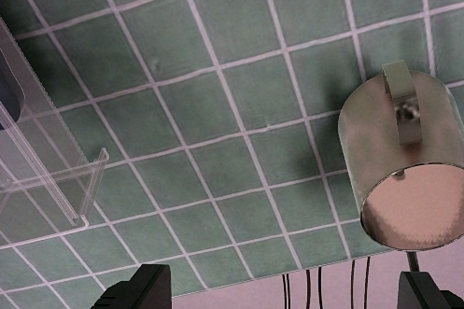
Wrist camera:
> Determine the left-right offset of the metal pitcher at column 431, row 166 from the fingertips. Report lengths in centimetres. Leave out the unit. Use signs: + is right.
8.7
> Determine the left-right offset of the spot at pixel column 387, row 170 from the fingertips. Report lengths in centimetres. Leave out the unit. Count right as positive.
4.7
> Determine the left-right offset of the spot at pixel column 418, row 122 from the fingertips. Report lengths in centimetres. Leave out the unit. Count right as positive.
6.0
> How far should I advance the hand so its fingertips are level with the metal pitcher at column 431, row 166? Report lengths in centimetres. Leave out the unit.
20.1
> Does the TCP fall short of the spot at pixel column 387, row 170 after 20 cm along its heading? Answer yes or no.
no
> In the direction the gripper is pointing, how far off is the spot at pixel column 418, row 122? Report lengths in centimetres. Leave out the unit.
12.0
